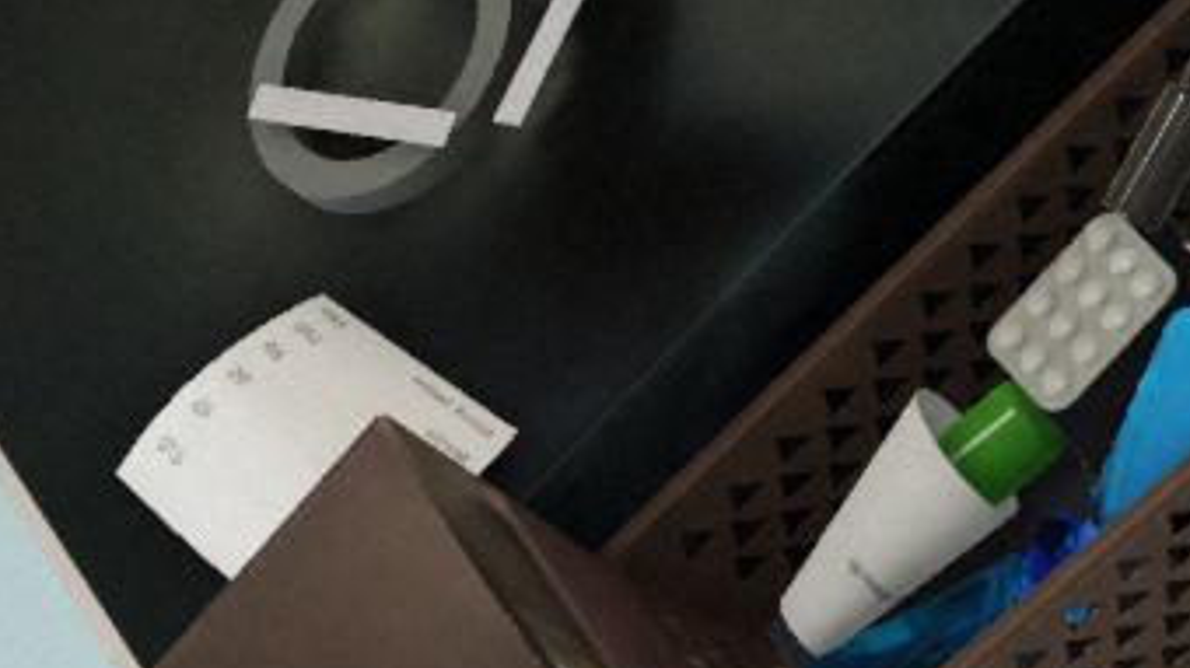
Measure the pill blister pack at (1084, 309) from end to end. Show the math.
Actual span ≈ 4.4 cm
Edges: (1015, 379), (1149, 245)
Span in pixels = sqrt((1149 - 1015)^2 + (379 - 245)^2) = 190 px
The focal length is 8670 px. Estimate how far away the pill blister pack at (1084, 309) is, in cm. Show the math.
Distance from the camera = focal length * actual span / span in pixels = 8670 * 4.4 / 190 = 200.8 cm
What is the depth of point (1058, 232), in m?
2.025
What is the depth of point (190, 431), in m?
2.064
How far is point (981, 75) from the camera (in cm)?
199.4
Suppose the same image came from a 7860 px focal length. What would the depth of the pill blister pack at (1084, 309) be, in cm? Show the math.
Distance from the camera = focal length * actual span / span in pixels = 7860 * 4.4 / 190 = 182.0 cm
